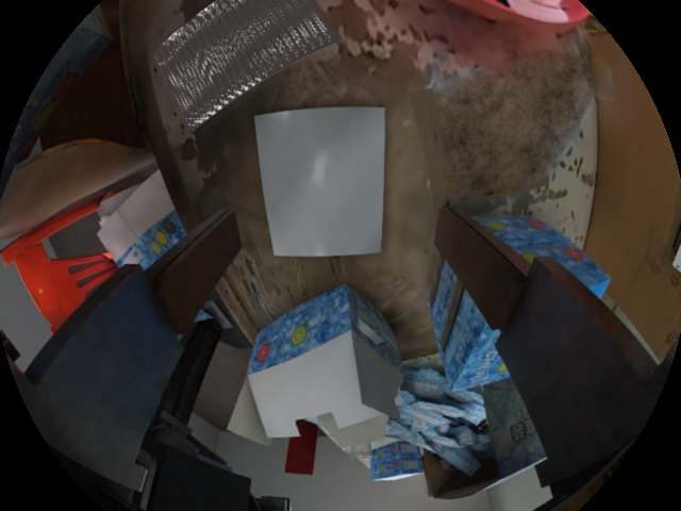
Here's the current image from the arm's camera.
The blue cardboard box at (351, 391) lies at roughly 260 millimetres from the camera.
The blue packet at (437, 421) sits 479 millimetres from the camera.
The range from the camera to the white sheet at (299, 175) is 274 millimetres.
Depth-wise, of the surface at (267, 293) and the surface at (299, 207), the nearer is the surface at (299, 207).
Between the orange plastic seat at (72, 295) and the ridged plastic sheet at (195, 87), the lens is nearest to the ridged plastic sheet.
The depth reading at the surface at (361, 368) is 243 millimetres.
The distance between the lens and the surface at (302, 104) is 237 millimetres.
